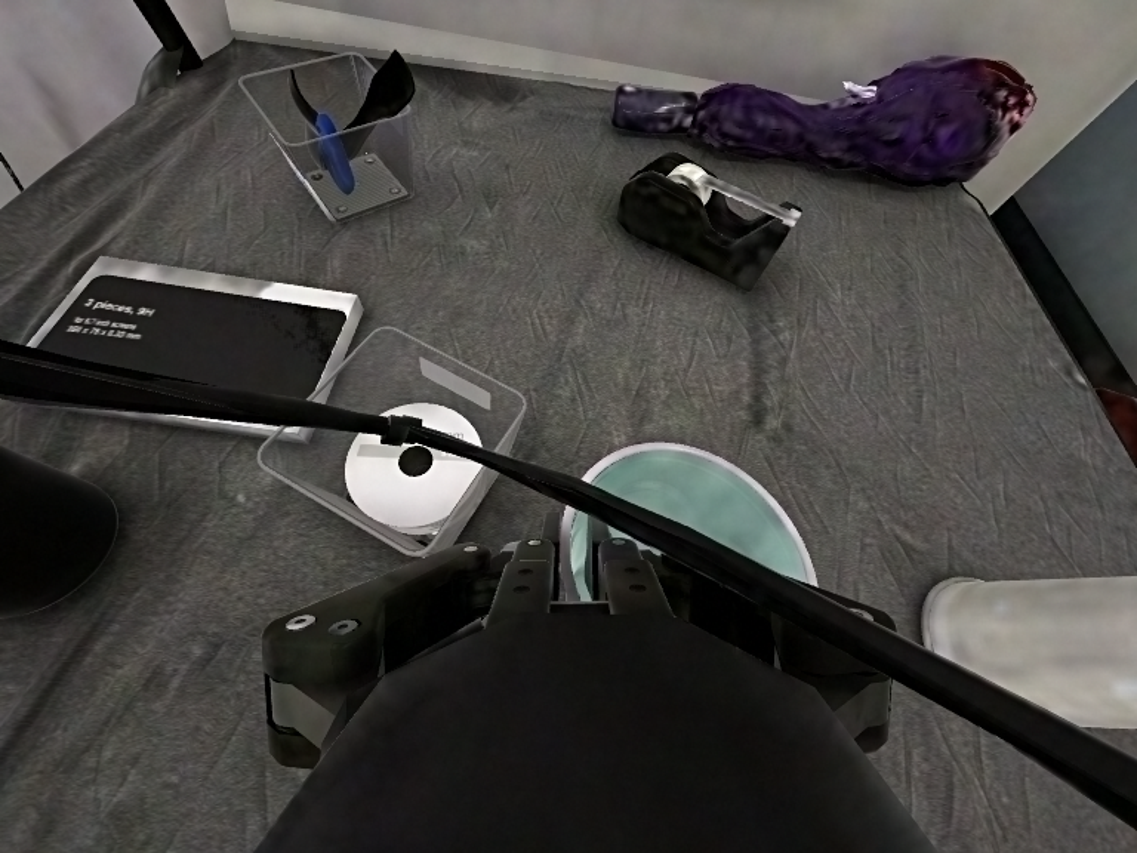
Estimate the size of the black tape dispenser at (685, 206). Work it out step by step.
Real size ≈ 14.0 cm
Endpoints: (629, 179), (777, 251)
Apparent size = √((777 − 629)² + (251 − 179)²) = 165 px
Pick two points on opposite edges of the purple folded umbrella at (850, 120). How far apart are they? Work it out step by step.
Real size ≈ 43.3 cm
Endpoints: (609, 120), (1025, 120)
Apparent size = 1025 − 609 = 416 px
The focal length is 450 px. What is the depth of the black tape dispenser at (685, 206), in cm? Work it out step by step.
Distance from the camera = focal length × real size / apparent size = 450 × 14.0 / 165 = 38.2 cm
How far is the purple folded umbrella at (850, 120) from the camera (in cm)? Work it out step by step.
Distance from the camera = focal length × real size / apparent size = 450 × 43.3 / 416 = 46.8 cm
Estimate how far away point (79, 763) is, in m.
0.22
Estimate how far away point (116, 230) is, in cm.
37.7
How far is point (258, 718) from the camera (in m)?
0.24
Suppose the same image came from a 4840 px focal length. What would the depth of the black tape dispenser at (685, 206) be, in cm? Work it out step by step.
Distance from the camera = focal length × real size / apparent size = 4840 × 14.0 / 165 = 410.7 cm
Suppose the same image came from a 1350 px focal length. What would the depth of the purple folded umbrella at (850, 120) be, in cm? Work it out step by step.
Distance from the camera = focal length × real size / apparent size = 1350 × 43.3 / 416 = 140.5 cm
